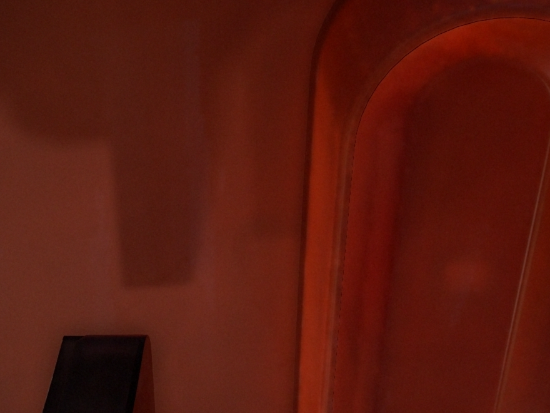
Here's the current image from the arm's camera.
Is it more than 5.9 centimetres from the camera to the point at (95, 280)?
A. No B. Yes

B. Yes

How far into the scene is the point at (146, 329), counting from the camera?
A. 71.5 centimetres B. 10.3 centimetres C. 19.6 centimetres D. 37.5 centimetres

B. 10.3 centimetres

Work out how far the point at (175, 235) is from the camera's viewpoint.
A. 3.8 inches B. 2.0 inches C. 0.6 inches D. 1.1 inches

A. 3.8 inches

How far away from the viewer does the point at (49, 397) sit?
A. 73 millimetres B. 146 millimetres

A. 73 millimetres

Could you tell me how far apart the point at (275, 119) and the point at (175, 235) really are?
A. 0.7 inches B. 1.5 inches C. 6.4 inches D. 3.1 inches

A. 0.7 inches

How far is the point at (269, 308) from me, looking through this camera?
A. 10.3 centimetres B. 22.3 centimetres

A. 10.3 centimetres

